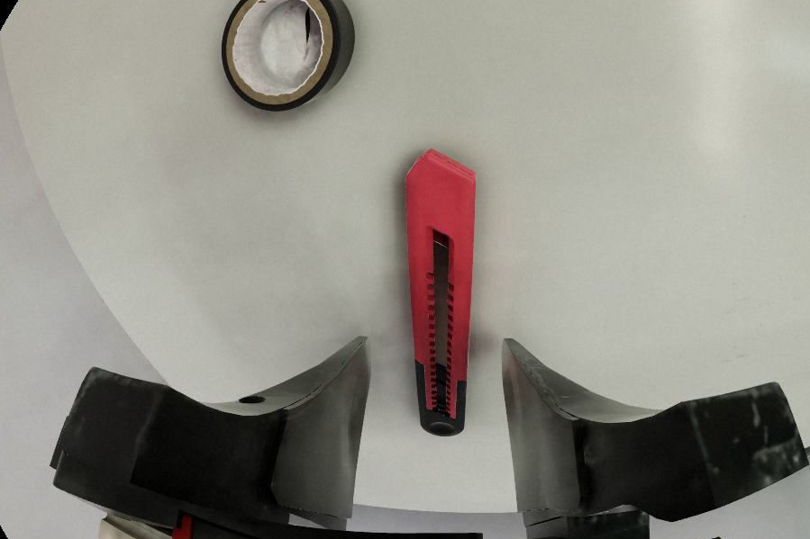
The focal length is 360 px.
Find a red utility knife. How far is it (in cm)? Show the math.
Position in the image: (437, 265)
Endpoints: (410, 291), (471, 293)
Size in the image = √((471 − 410)² + (293 − 291)²) = 61 px
Actual size ≈ 2.2 cm
Depth = focal length × actual size ÷ size in the image = 360 × 2.2 ÷ 61 = 13.0 cm
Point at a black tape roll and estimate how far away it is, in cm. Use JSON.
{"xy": [292, 24], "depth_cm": 8.2}
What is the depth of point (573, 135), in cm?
10.2
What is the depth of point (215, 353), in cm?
19.2
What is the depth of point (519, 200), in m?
0.117
